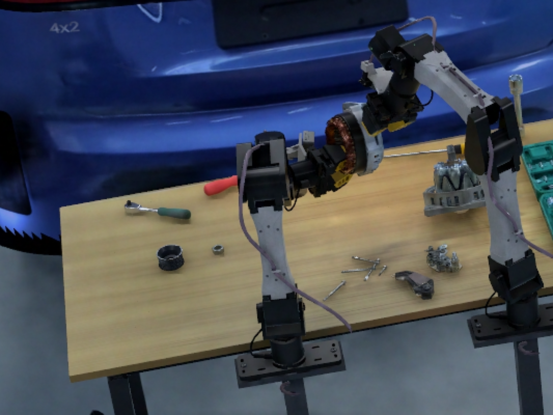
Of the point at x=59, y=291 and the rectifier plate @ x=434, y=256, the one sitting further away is the point at x=59, y=291.
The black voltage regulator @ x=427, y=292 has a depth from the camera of 4.49 meters.
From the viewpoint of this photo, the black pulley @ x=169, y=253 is 4.73 meters away.
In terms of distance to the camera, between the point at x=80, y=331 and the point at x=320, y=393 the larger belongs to the point at x=320, y=393.
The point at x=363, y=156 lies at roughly 4.50 meters from the camera.
